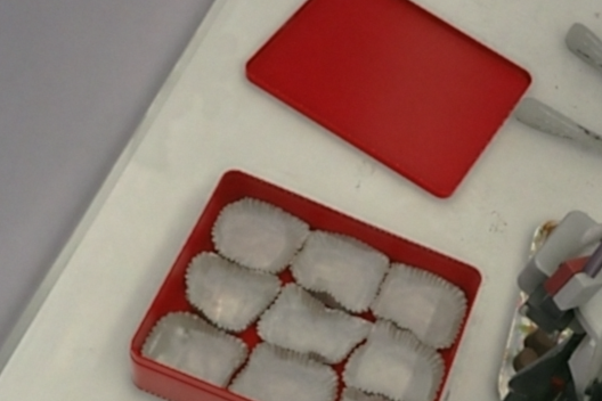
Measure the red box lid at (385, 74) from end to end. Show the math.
True span ≈ 25.2 cm
Opposite edges: (291, 16), (492, 140)
Span in pixels = √((492 − 291)² + (140 − 16)²) = 236 px
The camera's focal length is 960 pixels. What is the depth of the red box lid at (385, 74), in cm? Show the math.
Depth = focal length × true span / span in pixels = 960 × 25.2 / 236 = 102.5 cm
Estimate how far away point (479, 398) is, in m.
0.862
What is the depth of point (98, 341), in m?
0.812
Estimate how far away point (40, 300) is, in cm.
83.5
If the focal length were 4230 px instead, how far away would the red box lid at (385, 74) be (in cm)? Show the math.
Depth = focal length × true span / span in pixels = 4230 × 25.2 / 236 = 451.7 cm
